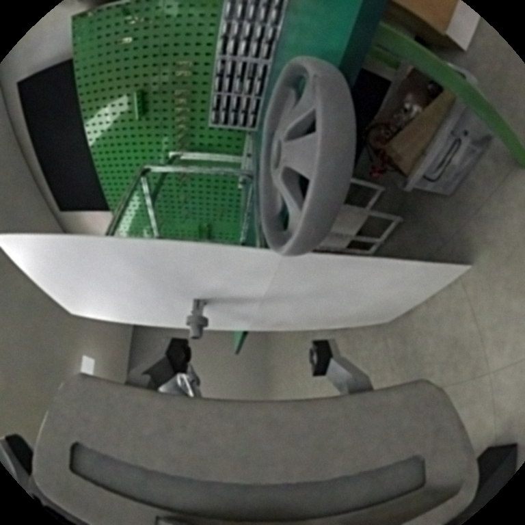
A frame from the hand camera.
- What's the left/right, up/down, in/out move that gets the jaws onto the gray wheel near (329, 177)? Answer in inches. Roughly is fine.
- Right by 3 inches, then up by 4 inches, then forward by 4 inches.
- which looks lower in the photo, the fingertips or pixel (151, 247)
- The fingertips.
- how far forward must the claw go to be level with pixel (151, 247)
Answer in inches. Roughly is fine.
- Approximately 13 inches.
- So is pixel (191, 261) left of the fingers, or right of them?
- Left.
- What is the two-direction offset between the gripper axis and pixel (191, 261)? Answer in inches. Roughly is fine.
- Left by 6 inches, then down by 4 inches.
